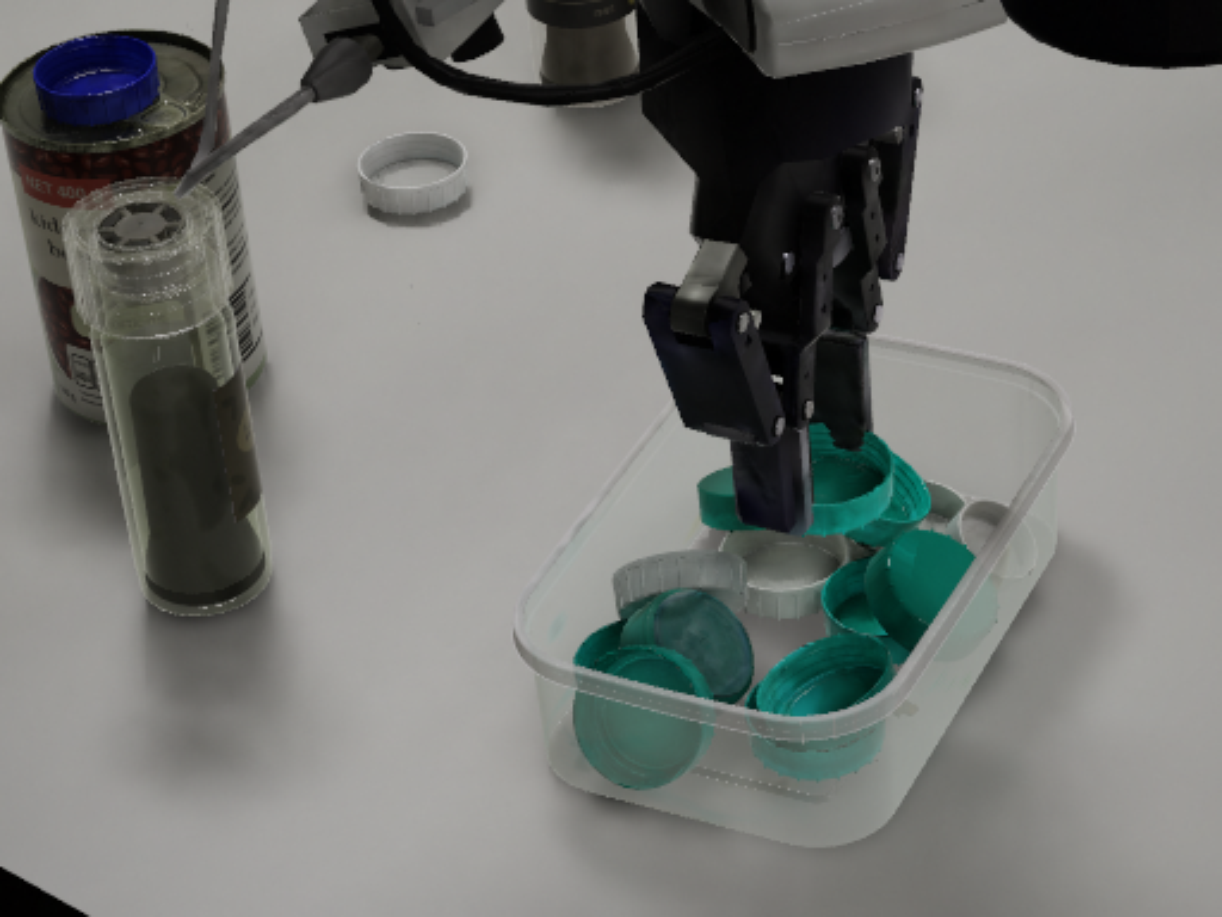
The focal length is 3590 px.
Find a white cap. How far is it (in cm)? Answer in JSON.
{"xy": [437, 180], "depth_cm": 130.7}
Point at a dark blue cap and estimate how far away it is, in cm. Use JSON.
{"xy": [125, 63], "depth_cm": 117.0}
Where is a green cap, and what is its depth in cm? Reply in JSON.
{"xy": [858, 505], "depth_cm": 100.8}
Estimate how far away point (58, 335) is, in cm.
118.4
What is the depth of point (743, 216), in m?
0.932
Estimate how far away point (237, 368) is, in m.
1.072
